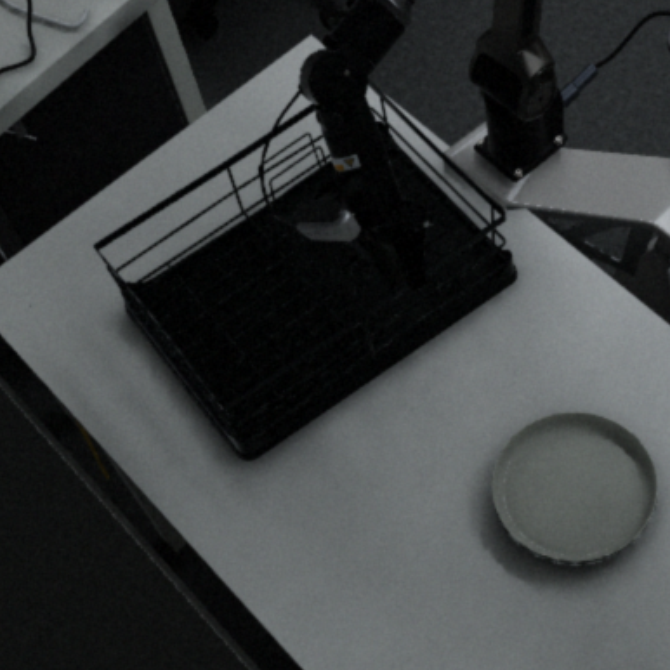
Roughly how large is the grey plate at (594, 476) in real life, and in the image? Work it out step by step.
Real span ≈ 18.5 cm
Edge pixels: (491, 486), (657, 486)
Span in pixels = 657 - 491 = 166 px
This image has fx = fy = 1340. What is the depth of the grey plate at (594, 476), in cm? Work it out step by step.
Distance from the camera = focal length * real span / span in pixels = 1340 * 18.5 / 166 = 149.3 cm
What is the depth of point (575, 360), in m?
1.598
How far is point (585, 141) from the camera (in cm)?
266.9
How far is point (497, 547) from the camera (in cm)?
150.9
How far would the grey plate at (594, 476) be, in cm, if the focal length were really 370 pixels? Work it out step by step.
Distance from the camera = focal length * real span / span in pixels = 370 * 18.5 / 166 = 41.2 cm
